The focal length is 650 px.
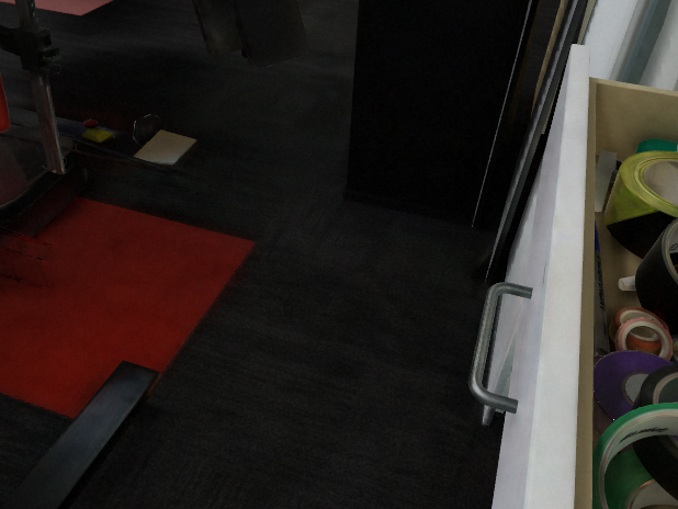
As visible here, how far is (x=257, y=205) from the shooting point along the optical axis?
1821 millimetres

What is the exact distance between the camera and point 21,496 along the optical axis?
41.29 inches

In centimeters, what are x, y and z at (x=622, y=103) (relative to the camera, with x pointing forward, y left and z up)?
(64.2, -28.4, 15.2)

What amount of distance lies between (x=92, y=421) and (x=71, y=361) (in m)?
0.248

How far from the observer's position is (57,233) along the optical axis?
167.8 centimetres

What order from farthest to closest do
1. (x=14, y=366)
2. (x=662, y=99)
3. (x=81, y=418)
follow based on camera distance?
(x=14, y=366) → (x=81, y=418) → (x=662, y=99)

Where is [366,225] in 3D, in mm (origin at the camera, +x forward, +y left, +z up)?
(1775, -76, 82)

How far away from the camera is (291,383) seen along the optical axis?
1355mm

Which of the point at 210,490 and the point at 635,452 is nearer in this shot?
the point at 635,452

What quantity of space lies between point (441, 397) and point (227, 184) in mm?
906

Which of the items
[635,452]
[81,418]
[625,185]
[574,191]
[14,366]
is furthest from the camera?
[14,366]

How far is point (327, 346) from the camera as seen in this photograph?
143.6cm

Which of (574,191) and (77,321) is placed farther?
(77,321)

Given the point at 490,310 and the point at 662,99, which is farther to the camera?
the point at 662,99

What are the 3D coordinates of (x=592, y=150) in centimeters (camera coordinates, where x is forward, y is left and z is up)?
(53.0, -20.8, 8.6)

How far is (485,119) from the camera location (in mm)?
1616

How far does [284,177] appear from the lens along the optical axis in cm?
194.0

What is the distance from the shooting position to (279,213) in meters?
1.798

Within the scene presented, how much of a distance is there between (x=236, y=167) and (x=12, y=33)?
4.460 feet

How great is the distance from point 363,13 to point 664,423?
137.1cm

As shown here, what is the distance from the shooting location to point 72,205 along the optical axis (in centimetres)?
177.2

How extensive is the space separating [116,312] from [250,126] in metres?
0.912

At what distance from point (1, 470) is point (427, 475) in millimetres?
745
